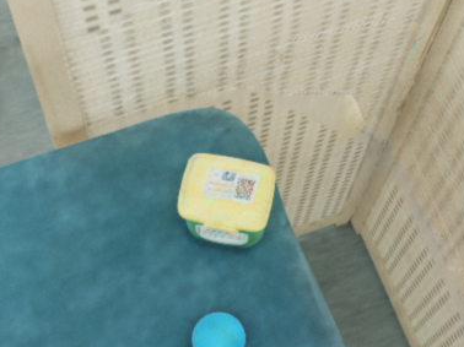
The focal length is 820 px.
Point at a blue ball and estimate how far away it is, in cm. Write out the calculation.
Location: (215, 345)
Edge pixels: (193, 339), (245, 339)
Apparent size = 245 - 193 = 52 px
Actual size ≈ 4.9 cm
Distance = focal length × actual size / apparent size = 820 × 4.9 / 52 = 77.3 cm
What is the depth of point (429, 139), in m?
1.203
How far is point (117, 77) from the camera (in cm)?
86.6
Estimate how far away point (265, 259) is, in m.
0.855
